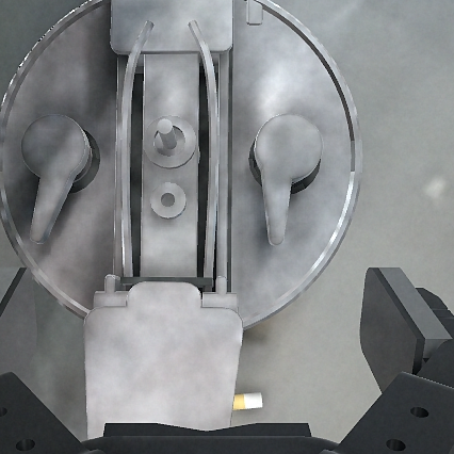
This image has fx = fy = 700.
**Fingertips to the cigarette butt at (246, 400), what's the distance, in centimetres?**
17.5

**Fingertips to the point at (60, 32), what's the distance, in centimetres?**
10.4

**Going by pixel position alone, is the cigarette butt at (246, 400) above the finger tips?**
no

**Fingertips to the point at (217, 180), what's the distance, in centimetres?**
4.5

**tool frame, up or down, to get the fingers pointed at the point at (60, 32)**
up

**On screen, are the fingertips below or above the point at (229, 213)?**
below

